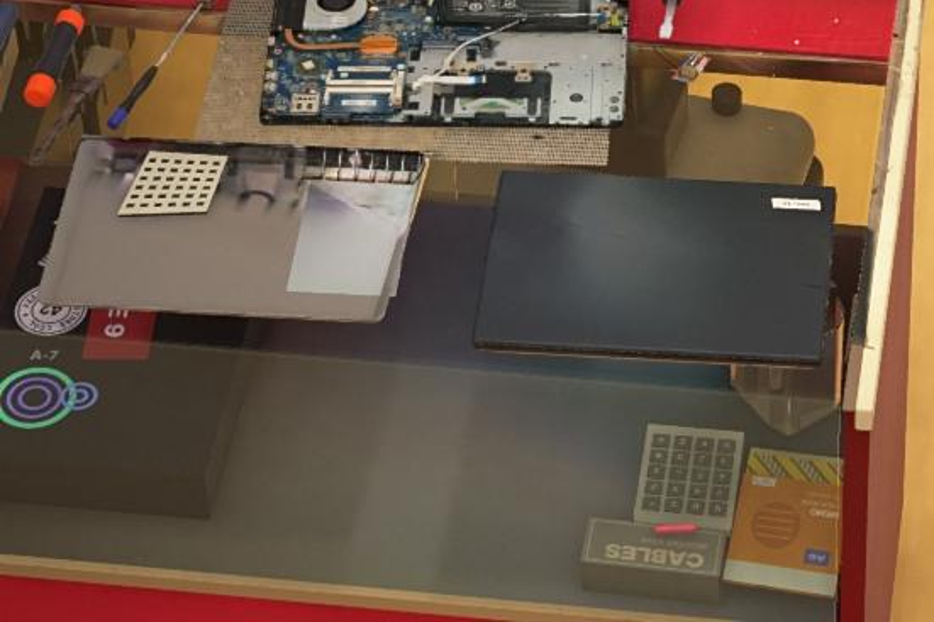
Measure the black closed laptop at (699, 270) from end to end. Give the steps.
Real span ~ 34.7 cm
Edge pixels: (485, 259), (830, 278)
Span in pixels = sqrt((830 - 485)**2 + (278 - 259)**2) = 346 px
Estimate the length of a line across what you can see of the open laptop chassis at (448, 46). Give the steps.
Real span ~ 39.0 cm
Edge pixels: (266, 45), (628, 48)
Span in pixels = sqrt((628 - 266)**2 + (48 - 45)**2) = 362 px
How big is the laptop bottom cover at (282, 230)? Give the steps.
Real span ~ 36.0 cm
Edge pixels: (57, 220), (406, 237)
Span in pixels = sqrt((406 - 57)**2 + (237 - 220)**2) = 349 px
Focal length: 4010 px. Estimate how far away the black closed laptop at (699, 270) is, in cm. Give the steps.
Distance from the camera = focal length * real span / span in pixels = 4010 * 34.7 / 346 = 402.2 cm
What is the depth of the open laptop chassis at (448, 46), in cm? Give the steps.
Distance from the camera = focal length * real span / span in pixels = 4010 * 39.0 / 362 = 432.0 cm
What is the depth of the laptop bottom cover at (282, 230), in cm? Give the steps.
Distance from the camera = focal length * real span / span in pixels = 4010 * 36.0 / 349 = 413.6 cm
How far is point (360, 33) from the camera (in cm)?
430.4
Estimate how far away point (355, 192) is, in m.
4.141
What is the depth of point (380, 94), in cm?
423.4
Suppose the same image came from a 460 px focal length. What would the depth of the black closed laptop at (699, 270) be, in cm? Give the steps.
Distance from the camera = focal length * real span / span in pixels = 460 * 34.7 / 346 = 46.1 cm
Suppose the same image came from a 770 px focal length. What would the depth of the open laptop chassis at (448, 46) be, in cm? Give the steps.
Distance from the camera = focal length * real span / span in pixels = 770 * 39.0 / 362 = 83.0 cm
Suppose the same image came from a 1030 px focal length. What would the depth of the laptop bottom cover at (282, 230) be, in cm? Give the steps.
Distance from the camera = focal length * real span / span in pixels = 1030 * 36.0 / 349 = 106.2 cm
